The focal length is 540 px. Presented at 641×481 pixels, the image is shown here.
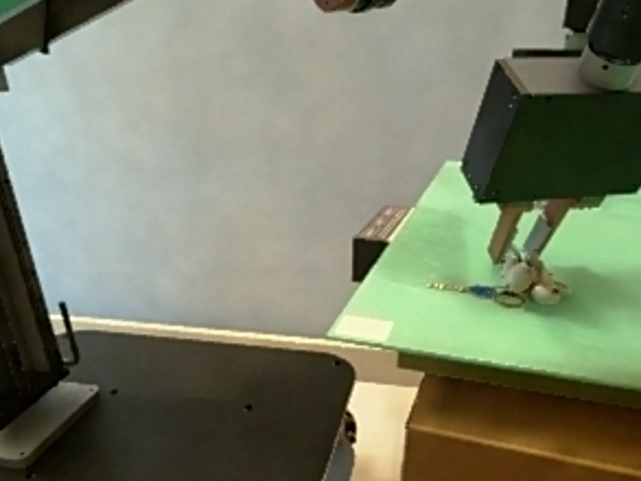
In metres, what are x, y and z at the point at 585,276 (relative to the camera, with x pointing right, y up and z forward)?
(0.233, -0.034, 0.463)

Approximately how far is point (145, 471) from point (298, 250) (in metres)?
0.740

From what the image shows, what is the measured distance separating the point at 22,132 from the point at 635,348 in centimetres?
144.4

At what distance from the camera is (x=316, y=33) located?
117.6 cm

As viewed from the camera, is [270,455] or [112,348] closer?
[270,455]

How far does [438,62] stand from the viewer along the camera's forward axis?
1135 millimetres

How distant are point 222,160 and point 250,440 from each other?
0.756 m

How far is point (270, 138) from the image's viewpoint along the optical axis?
1.264 metres

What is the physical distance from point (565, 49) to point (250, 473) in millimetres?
620

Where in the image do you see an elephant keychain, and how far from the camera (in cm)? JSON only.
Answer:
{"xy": [532, 287], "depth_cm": 40.0}

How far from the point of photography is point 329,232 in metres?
1.298

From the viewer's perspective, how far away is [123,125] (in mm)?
1338

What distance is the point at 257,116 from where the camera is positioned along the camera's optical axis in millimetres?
1256

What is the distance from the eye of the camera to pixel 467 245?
1.750 feet

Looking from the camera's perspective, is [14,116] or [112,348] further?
[14,116]

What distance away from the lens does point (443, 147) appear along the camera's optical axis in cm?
118.0

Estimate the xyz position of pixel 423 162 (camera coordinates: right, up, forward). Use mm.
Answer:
(224, 156, 1199)

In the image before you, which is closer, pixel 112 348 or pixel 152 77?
pixel 112 348
